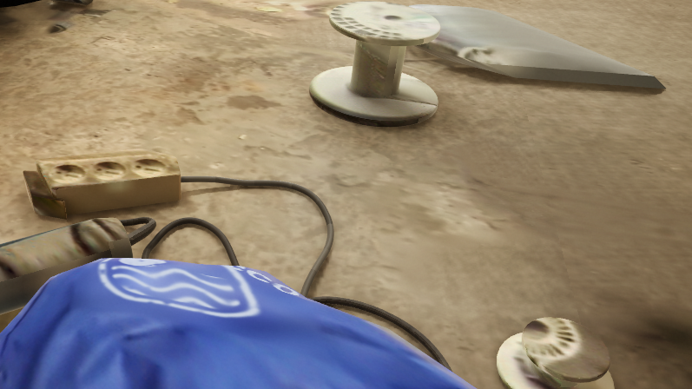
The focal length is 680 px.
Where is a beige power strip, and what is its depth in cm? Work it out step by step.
Position in the image: (99, 179)
Endpoints: (26, 192), (180, 175)
Apparent span = sqrt((180 - 26)^2 + (192 - 175)^2) = 155 px
Physical span: about 17.1 cm
Depth = focal length * physical span / apparent span = 680 * 17.1 / 155 = 75.0 cm
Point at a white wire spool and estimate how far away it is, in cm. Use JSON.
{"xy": [369, 101], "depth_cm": 103.1}
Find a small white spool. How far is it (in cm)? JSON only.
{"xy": [537, 362], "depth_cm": 58.8}
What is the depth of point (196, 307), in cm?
51.1
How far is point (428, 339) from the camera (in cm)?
64.3
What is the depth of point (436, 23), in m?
1.008
